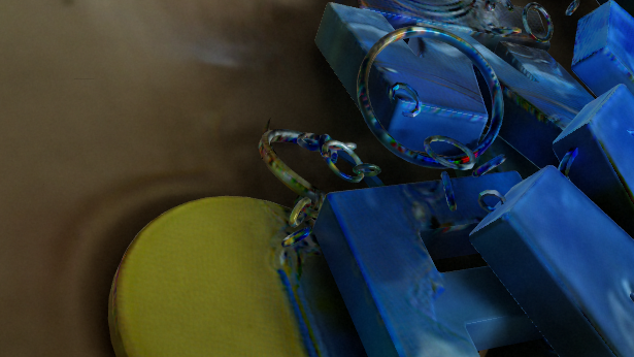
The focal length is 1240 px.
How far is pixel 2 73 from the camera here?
196 mm

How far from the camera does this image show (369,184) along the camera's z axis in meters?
0.21

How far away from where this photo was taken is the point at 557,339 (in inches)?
6.73

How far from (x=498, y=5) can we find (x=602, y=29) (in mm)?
26

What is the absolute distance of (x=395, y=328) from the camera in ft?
0.55

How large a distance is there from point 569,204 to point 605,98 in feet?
0.09

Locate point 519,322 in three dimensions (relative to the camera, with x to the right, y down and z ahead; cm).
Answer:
(2.9, 2.1, 17.8)

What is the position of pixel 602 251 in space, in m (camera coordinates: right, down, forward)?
(0.041, 0.010, 0.175)

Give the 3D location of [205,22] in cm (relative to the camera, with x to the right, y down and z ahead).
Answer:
(-2.0, -2.8, 22.2)

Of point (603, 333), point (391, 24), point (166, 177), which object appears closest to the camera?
point (603, 333)

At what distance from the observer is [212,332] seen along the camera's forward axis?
0.17 meters

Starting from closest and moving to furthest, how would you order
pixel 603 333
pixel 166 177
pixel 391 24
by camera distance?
pixel 603 333 < pixel 166 177 < pixel 391 24

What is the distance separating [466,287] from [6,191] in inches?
2.68

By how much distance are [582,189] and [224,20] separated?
7.3cm

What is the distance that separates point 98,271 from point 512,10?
0.10 m

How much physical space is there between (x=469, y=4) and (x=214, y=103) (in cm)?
6.0

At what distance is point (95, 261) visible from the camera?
17.9cm

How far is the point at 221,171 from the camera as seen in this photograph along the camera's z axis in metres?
0.20

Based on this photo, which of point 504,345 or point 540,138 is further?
point 540,138

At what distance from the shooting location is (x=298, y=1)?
23.5cm

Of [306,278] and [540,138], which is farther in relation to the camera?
[540,138]

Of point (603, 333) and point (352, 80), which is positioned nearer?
point (603, 333)

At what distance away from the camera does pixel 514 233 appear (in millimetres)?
167
